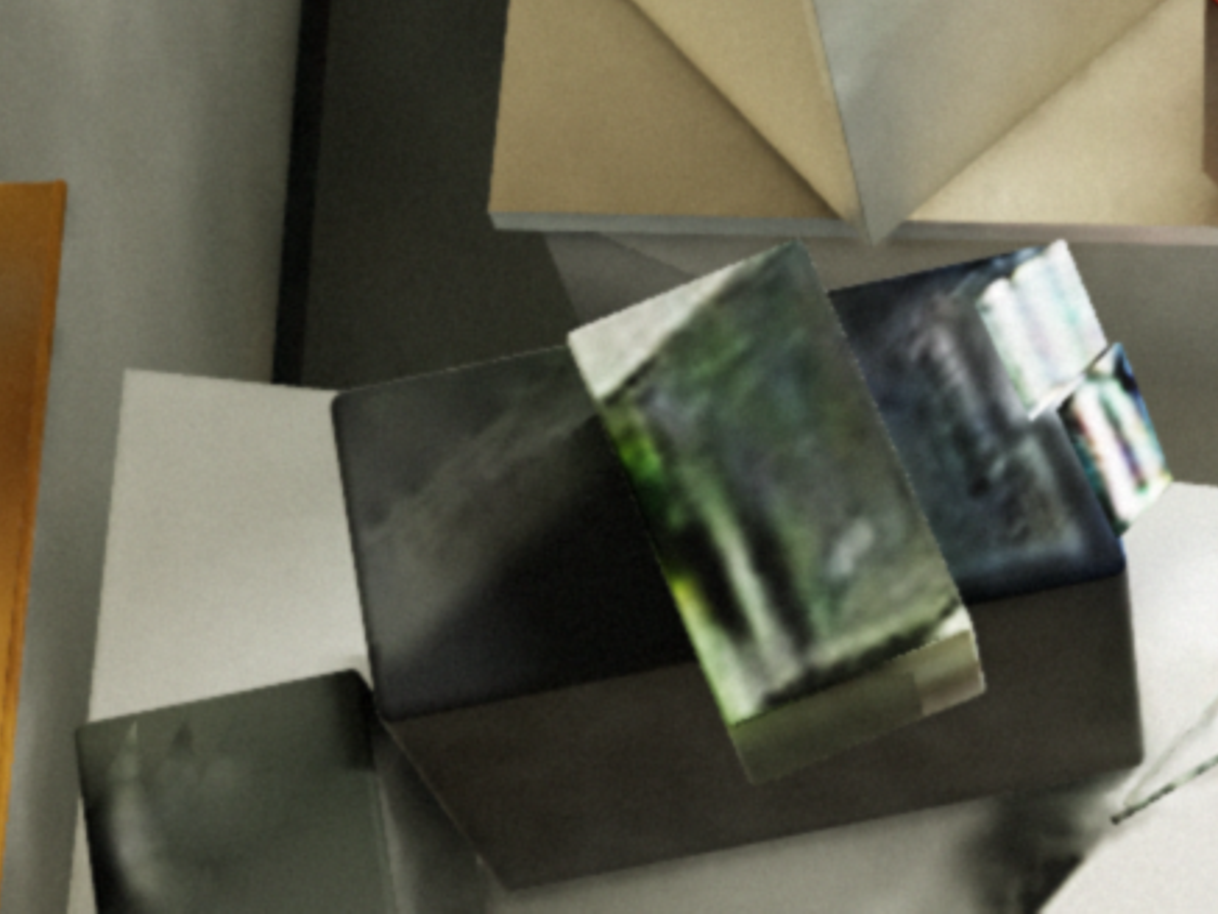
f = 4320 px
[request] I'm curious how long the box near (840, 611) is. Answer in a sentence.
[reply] In real life, the box near (840, 611) is about 25cm long.
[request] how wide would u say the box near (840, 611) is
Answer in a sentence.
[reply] In reality, the box near (840, 611) is 13cm wide.
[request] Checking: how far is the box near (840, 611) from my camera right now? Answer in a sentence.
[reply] The distance between the lens and the box near (840, 611) is 211cm.
